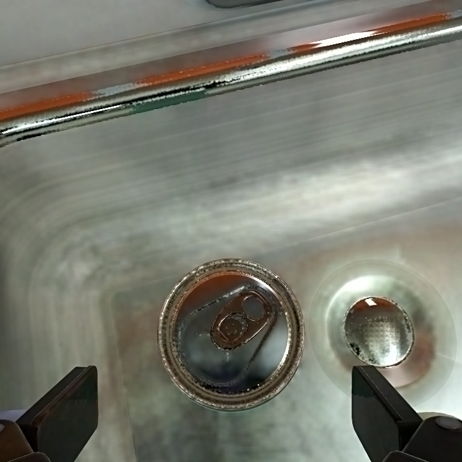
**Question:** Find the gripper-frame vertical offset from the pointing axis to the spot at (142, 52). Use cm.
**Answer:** 13 cm up.

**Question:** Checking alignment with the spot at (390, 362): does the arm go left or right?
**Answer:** Right.

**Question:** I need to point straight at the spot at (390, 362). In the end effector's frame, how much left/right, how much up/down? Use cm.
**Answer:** 10 cm right, then 3 cm down.

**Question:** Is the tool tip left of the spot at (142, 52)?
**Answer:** No.

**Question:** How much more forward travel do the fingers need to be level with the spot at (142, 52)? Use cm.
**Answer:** 4 cm.

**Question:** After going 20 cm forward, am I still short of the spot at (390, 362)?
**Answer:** No.

